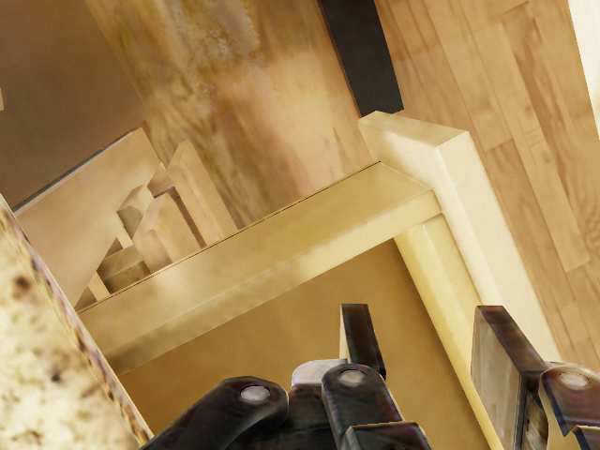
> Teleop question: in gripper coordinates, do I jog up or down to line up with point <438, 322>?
Down.
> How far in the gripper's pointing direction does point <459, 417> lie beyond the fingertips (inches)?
9.9 inches.
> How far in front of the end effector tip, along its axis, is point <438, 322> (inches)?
8.9 inches.
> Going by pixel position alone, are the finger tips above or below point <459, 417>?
Above.
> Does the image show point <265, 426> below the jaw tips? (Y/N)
Y.
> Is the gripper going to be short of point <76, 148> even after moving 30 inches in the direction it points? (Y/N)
N.
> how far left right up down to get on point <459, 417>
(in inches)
Right: 3.1 inches; down: 7.1 inches.
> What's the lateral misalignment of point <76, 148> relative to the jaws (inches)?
Left: 7.7 inches.
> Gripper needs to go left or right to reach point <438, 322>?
Right.
